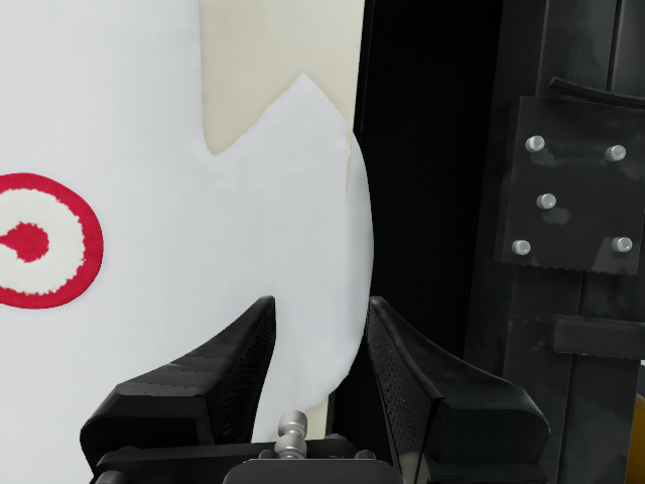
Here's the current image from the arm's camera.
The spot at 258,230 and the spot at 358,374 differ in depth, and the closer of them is the spot at 258,230.
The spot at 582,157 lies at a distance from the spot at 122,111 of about 26.8 centimeters.
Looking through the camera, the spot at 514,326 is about 15.8 centimeters away.
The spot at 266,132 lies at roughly 15.7 centimeters from the camera.
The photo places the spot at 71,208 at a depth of 15.7 centimeters.
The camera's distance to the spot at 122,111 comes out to 15.7 centimeters.
